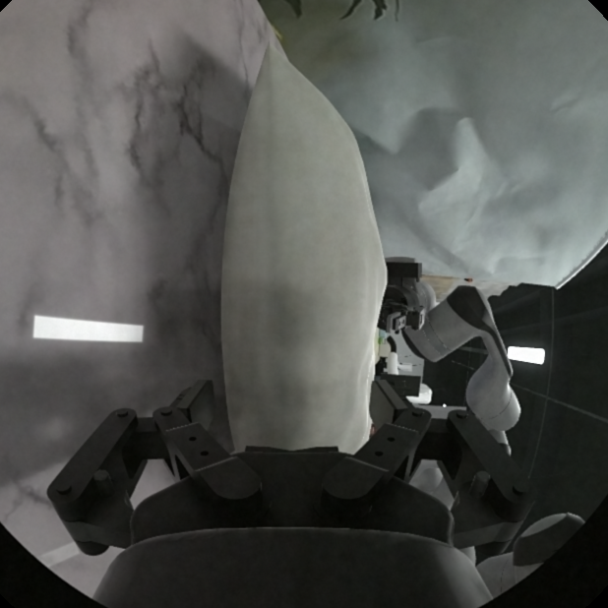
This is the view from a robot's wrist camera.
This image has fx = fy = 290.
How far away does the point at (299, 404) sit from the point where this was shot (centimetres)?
Roughly 14.7 cm from the viewpoint.

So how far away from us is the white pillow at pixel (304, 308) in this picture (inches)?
About 5.6 in.

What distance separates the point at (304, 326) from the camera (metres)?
Roughly 0.143 m.

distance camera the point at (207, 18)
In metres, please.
The camera is 0.128 m from the point at (207, 18).

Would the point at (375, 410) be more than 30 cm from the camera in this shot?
no

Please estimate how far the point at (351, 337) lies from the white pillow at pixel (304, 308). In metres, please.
It's about 0.044 m.

